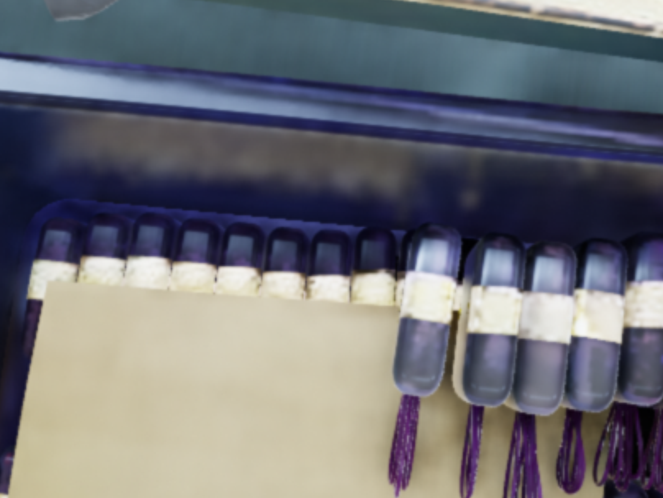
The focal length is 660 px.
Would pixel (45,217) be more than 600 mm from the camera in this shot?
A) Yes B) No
B
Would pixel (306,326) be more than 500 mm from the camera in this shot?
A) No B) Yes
A
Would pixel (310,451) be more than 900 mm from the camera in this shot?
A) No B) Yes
A
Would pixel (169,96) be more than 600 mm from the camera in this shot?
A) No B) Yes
A
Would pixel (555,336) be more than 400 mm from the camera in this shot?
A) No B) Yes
A
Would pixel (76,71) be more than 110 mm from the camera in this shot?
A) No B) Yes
B
